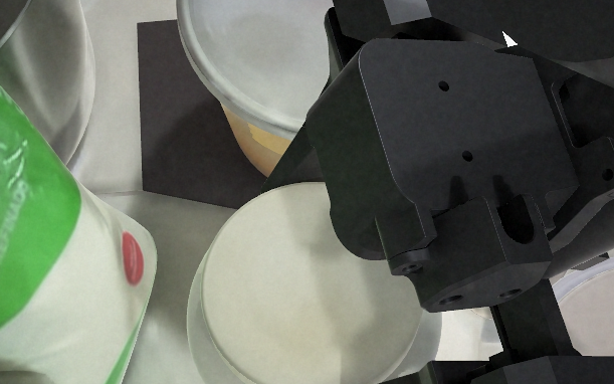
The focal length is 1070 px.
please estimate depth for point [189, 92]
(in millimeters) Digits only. 582
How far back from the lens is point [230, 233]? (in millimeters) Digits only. 377
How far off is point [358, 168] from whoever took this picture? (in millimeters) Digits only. 263
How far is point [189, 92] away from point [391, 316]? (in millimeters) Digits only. 255
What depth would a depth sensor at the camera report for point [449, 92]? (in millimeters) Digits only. 271
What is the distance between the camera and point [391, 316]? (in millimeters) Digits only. 365
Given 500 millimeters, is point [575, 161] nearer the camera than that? yes
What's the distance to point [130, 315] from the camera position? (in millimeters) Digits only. 496
